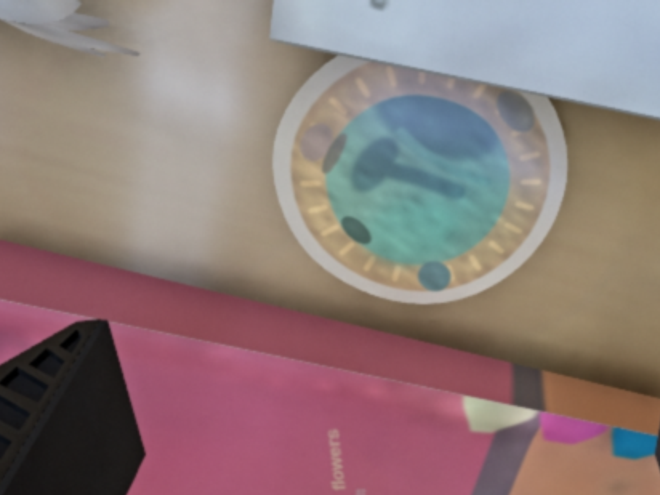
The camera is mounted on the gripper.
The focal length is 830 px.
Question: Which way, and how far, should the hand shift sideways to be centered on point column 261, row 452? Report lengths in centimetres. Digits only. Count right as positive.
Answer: -3.8

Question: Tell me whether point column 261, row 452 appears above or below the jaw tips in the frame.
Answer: below

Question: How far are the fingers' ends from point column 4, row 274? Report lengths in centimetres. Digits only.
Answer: 10.0

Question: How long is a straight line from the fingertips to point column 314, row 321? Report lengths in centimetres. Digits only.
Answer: 6.5

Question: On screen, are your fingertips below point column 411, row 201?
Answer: yes

